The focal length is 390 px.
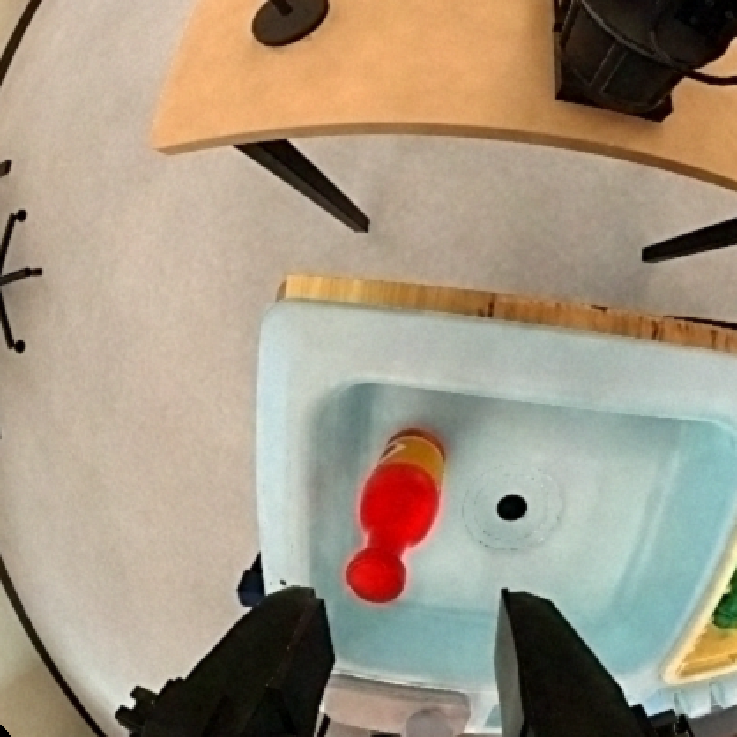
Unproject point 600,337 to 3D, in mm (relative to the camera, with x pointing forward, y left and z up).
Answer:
(130, -87, 11)

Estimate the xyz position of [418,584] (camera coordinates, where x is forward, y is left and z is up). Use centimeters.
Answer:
(22.3, -2.7, -13.8)

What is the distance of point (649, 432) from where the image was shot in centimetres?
17.7

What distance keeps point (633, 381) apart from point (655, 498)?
0.366 ft

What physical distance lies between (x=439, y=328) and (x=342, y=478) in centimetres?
9.9

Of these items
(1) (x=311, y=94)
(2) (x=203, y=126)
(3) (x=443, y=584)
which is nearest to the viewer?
(3) (x=443, y=584)

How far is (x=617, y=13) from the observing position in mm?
110

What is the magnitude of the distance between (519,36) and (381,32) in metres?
0.108

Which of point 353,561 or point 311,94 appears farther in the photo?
point 311,94

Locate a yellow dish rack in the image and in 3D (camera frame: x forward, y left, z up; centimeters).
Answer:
(713, 646), at (13.3, -20.6, -18.5)

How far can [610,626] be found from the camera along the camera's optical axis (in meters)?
0.185

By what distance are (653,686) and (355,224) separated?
2.921 ft

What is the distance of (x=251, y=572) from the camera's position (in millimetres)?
260

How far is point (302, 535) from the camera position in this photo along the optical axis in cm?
17.3

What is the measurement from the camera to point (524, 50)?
20.8cm

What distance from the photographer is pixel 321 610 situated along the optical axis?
0.077 meters

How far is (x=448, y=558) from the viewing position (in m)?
0.216

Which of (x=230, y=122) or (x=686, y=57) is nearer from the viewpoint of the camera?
(x=686, y=57)
